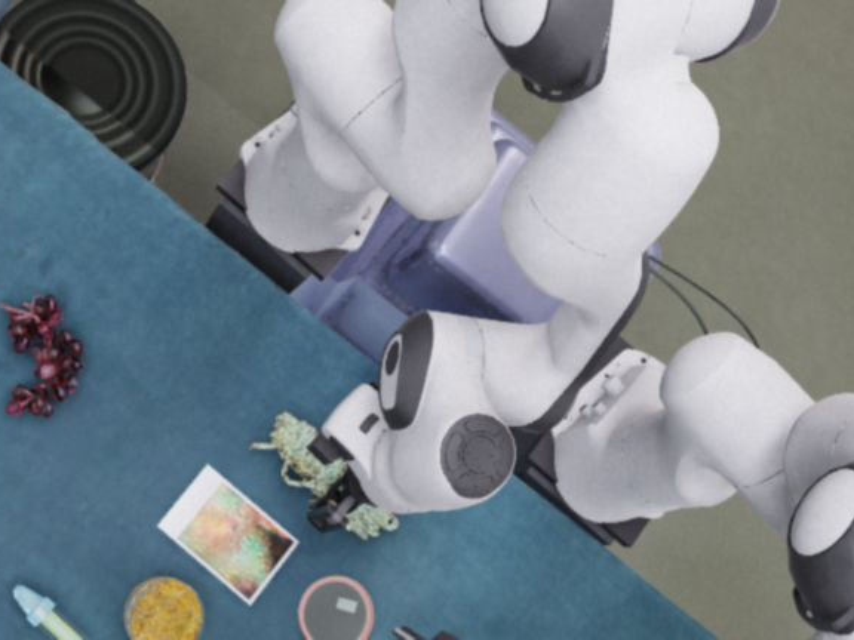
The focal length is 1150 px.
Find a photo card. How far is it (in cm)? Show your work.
Location: (217, 531)
Opposite edges: (182, 495), (274, 573)
Span in pixels = √((274 − 182)² + (573 − 495)²) = 121 px
Actual span ≈ 13.8 cm
Distance = focal length × actual span / span in pixels = 1150 × 13.8 / 121 = 131.2 cm
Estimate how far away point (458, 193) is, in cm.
103.3
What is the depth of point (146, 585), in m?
1.236
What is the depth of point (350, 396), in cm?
110.5
